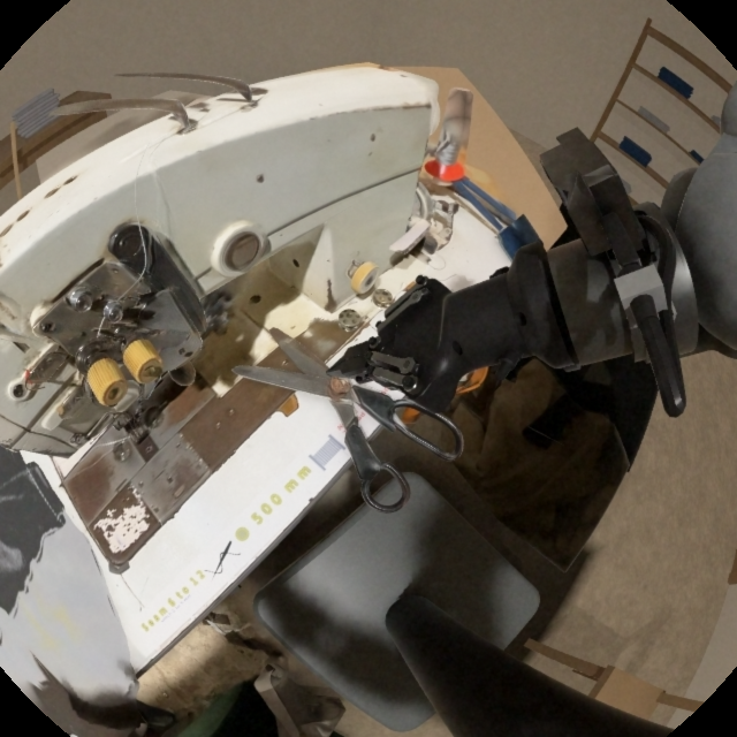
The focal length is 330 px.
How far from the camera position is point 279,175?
18.5 cm

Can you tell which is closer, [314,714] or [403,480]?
[403,480]

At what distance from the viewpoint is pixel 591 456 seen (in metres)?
0.75

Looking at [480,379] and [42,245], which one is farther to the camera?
[480,379]

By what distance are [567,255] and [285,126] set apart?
0.18 meters

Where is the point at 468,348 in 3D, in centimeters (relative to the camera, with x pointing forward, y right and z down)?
(17.1, 5.4, -1.1)

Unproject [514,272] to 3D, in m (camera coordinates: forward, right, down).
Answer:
(0.143, 0.071, -0.047)

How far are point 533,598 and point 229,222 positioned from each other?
102.0 cm

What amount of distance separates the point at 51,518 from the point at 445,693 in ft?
1.63

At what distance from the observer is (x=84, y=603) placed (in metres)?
0.18

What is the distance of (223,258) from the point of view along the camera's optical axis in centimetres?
19.3

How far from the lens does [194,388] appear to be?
308 mm

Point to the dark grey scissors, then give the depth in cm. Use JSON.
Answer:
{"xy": [344, 393], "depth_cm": 31.2}

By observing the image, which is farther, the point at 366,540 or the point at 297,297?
the point at 366,540

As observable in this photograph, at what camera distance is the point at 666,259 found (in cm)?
7.0

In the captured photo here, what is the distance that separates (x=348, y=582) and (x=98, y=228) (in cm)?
79.8

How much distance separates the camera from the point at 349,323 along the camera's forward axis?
352 mm

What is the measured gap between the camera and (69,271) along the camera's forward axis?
11.2 centimetres
